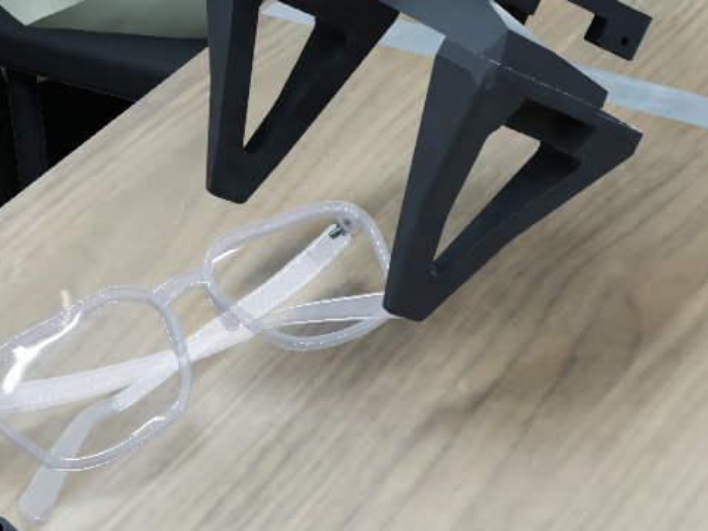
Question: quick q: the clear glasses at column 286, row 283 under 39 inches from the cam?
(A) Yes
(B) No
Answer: A

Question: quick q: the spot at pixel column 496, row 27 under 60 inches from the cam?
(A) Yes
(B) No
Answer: A

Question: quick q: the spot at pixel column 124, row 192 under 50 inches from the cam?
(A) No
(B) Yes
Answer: B

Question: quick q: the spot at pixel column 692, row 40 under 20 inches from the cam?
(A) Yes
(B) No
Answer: B

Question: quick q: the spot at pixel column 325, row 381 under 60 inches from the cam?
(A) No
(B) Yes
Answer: B

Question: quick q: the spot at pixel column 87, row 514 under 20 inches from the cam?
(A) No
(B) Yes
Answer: A

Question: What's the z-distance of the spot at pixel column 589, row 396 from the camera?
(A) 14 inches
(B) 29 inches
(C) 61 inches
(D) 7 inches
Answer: B

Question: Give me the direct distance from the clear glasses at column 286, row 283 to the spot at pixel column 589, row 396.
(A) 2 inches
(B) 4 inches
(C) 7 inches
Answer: B

